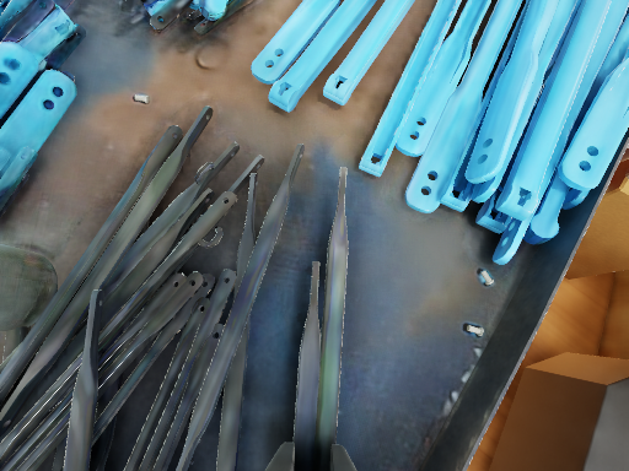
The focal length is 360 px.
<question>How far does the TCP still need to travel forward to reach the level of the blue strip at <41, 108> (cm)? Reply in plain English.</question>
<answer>The gripper's remaining advance to be level with the blue strip at <41, 108> is 5.6 centimetres.</answer>
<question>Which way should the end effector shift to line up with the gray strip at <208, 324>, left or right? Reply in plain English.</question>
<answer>The gray strip at <208, 324> is positioned to the gripper's left.</answer>
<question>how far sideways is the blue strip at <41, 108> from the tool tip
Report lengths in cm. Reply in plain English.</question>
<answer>The side-to-side move that centers the gripper on the blue strip at <41, 108> is 10.0 centimetres left.</answer>
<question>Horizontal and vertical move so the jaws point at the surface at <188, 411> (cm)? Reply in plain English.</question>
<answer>Pointing the fingers straight at the surface at <188, 411> calls for a shift of 3.7 centimetres left and 0.5 centimetres up.</answer>
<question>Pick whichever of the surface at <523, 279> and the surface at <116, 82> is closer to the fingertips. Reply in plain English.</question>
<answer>Out of the surface at <523, 279> and the surface at <116, 82>, the TCP is closer to the surface at <523, 279>.</answer>
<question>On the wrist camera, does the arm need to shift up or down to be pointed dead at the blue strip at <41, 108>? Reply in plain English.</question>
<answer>In the camera picture, the jaws need to travel toward the blue strip at <41, 108> by going up.</answer>
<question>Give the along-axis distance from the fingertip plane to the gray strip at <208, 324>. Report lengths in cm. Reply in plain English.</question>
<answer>The approach-axis offset between the TCP and the gray strip at <208, 324> is 2.5 centimetres.</answer>
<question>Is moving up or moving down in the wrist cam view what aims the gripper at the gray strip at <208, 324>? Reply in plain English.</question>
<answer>Going by the hand-eye camera, the hand must shift toward the gray strip at <208, 324> up.</answer>
